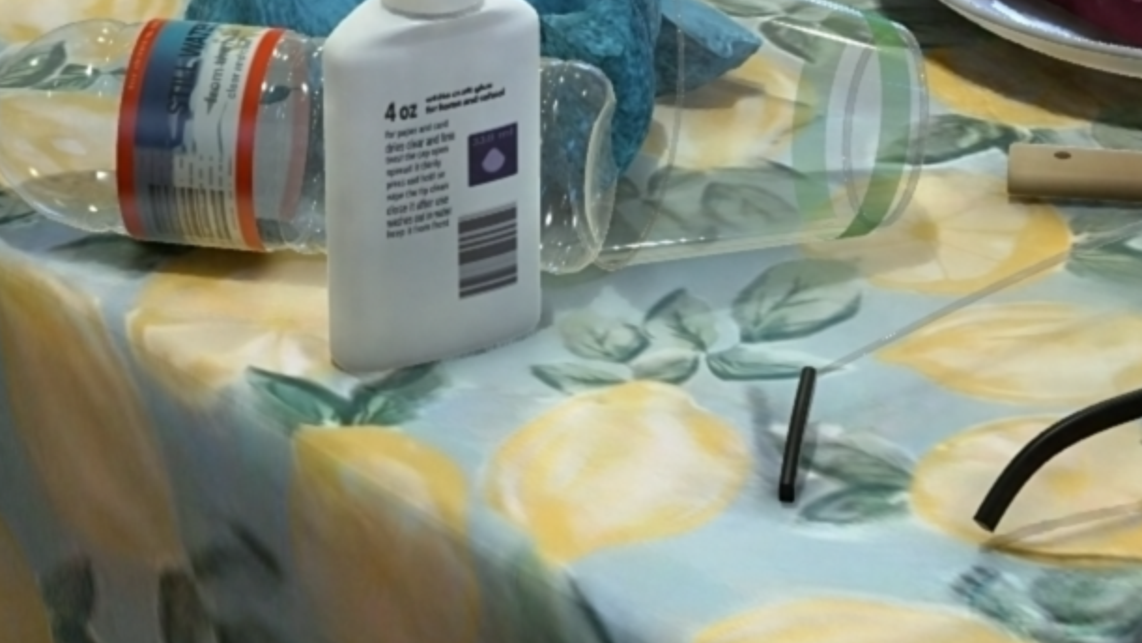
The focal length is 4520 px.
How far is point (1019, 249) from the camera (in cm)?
131.2
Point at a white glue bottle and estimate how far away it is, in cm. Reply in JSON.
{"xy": [425, 296], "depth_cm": 123.4}
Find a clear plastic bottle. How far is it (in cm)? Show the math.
Position in the image: (236, 169)
Edges: (142, 239), (162, 18)
Size in the image = sqrt((162 - 142)**2 + (239 - 18)**2) = 222 px
Physical size ~ 6.3 cm
Depth = focal length * physical size / size in the image = 4520 * 6.3 / 222 = 128.3 cm
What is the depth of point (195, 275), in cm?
129.0
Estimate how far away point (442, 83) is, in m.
1.21
